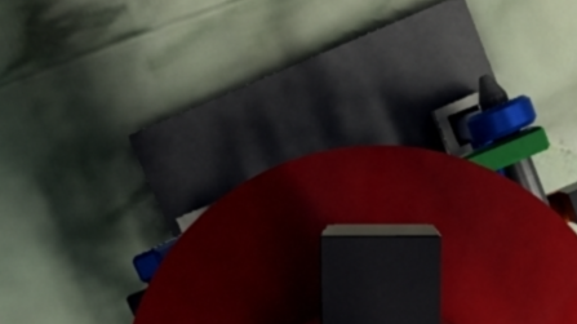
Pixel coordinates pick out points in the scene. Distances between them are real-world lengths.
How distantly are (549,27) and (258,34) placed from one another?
0.171m

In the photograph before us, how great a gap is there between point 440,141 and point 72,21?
22.7 cm

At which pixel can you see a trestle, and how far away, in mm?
[515,115], 300 mm

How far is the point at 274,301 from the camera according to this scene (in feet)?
0.539

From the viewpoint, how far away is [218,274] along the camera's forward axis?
0.176 metres

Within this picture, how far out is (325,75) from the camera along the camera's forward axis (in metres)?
0.454

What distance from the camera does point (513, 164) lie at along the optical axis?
308 mm

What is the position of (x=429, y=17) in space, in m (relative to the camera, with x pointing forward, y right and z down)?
(0.447, 0.081, -0.082)

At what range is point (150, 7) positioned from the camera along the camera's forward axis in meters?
0.477

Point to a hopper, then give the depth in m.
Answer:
[502,158], 0.303 m

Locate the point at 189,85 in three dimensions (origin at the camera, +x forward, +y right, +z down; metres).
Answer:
(0.476, -0.057, -0.044)

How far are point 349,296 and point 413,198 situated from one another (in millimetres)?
51

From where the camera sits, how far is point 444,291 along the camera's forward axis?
6.23 inches

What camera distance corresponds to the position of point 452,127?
42.6cm

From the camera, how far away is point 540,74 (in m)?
0.452

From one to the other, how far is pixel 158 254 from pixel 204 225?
14.4 centimetres
